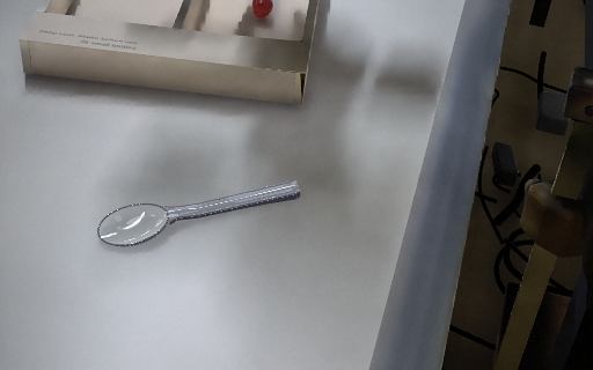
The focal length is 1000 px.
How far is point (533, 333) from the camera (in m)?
1.33
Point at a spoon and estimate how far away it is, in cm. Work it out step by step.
Pixel: (148, 222)
Opposite edges: (98, 235), (271, 185)
Size in the image = sqrt((271 - 98)^2 + (235 - 185)^2) = 180 px
Real size: about 10.3 cm
Depth = focal length * real size / size in the image = 1000 * 10.3 / 180 = 57.2 cm
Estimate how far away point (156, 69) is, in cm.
63.6
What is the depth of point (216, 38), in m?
0.65
